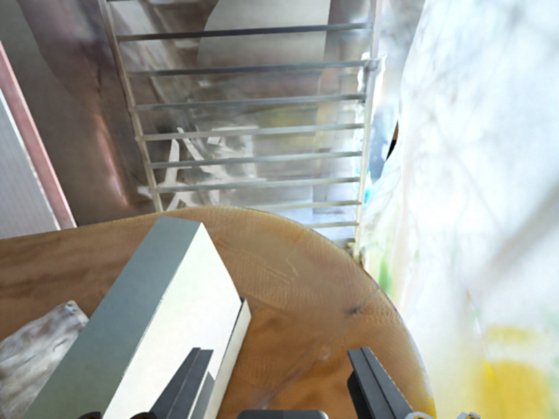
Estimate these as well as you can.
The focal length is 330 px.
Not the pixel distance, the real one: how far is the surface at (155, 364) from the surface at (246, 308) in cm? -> 25.1 centimetres
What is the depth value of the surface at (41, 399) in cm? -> 29.7 centimetres
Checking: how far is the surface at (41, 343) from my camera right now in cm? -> 57.4 centimetres
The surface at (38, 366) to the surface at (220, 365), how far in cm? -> 32.8 centimetres
